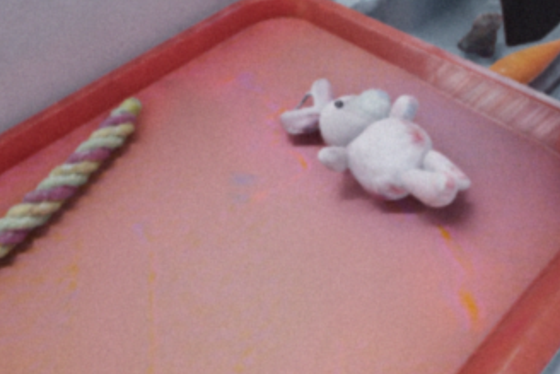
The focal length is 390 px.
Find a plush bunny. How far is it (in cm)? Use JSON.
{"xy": [386, 168], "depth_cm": 17.4}
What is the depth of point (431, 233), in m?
0.181
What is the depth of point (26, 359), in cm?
17.4
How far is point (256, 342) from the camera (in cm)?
16.3
